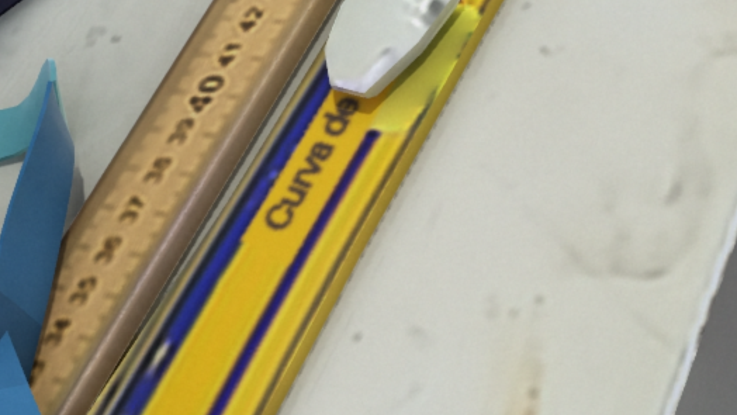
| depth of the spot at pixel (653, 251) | 42 centimetres |
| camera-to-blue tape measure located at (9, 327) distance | 46 centimetres |
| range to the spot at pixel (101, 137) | 51 centimetres |
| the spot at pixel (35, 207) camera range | 47 centimetres |
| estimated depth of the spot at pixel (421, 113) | 46 centimetres |
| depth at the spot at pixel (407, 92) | 47 centimetres |
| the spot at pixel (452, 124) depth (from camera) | 46 centimetres |
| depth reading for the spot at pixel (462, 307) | 43 centimetres |
